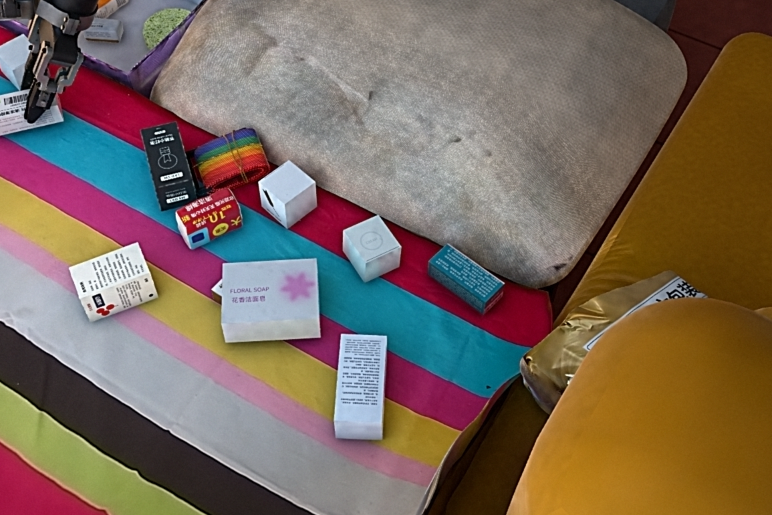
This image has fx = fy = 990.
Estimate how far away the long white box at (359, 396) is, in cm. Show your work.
Real size ≈ 9.1 cm
Endpoints: (357, 439), (363, 335)
Size in pixels = √((363 - 357)² + (439 - 335)²) = 104 px
Distance = focal length × real size / size in pixels = 990 × 9.1 / 104 = 86.6 cm
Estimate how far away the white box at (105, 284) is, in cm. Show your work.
Real size ≈ 6.8 cm
Endpoints: (78, 295), (148, 269)
Size in pixels = √((148 - 78)² + (295 - 269)²) = 75 px
Distance = focal length × real size / size in pixels = 990 × 6.8 / 75 = 89.8 cm
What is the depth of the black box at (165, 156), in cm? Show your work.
Real size ≈ 9.1 cm
Endpoints: (158, 125), (179, 207)
Size in pixels = √((179 - 158)² + (207 - 125)²) = 85 px
Distance = focal length × real size / size in pixels = 990 × 9.1 / 85 = 106.0 cm
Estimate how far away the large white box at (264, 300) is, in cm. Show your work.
Real size ≈ 8.7 cm
Endpoints: (221, 303), (318, 298)
Size in pixels = √((318 - 221)² + (303 - 298)²) = 97 px
Distance = focal length × real size / size in pixels = 990 × 8.7 / 97 = 88.8 cm
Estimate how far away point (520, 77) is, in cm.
104.5
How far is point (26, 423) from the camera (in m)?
0.883
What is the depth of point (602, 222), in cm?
103.9
